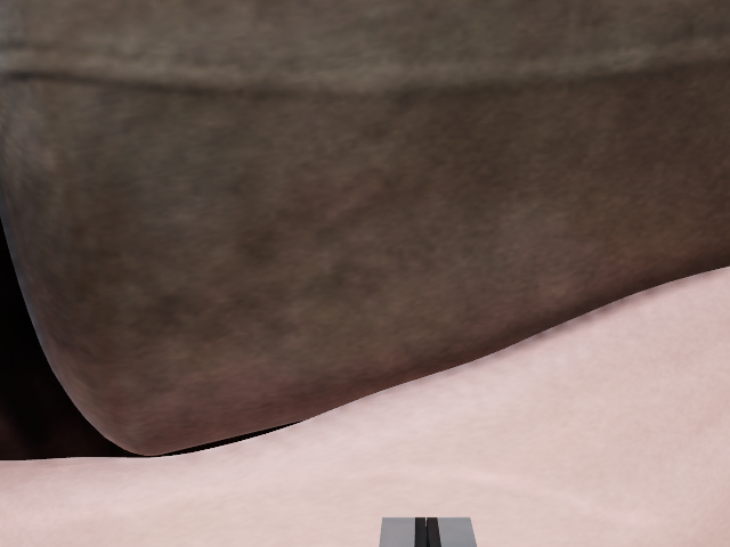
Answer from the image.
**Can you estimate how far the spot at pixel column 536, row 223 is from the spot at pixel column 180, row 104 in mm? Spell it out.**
one hundred nineteen millimetres

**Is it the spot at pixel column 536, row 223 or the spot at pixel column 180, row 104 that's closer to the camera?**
the spot at pixel column 180, row 104

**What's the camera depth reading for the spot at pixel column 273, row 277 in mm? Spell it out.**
two hundred eighty-four millimetres

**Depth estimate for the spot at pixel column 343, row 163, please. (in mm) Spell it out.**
two hundred seventy millimetres

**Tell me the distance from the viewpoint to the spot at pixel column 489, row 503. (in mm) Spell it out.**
two hundred eighty-two millimetres

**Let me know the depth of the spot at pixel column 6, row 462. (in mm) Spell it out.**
three hundred four millimetres

